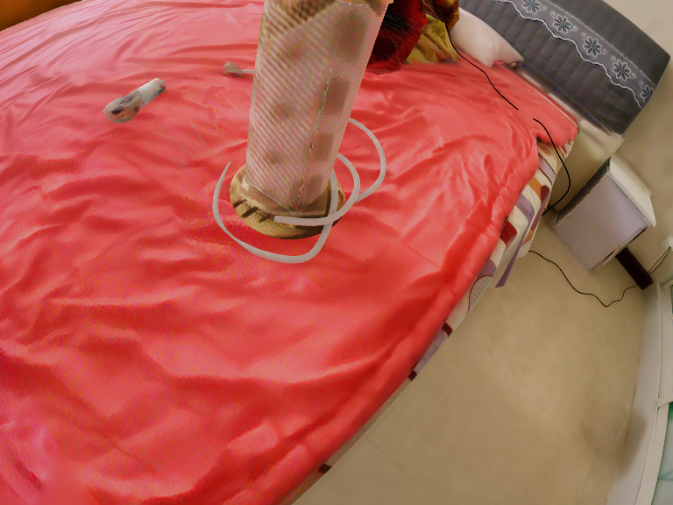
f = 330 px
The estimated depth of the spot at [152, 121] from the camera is 41 cm.
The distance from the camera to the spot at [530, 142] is 71 cm.
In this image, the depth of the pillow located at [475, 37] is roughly 108 cm.
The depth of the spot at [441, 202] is 45 cm.
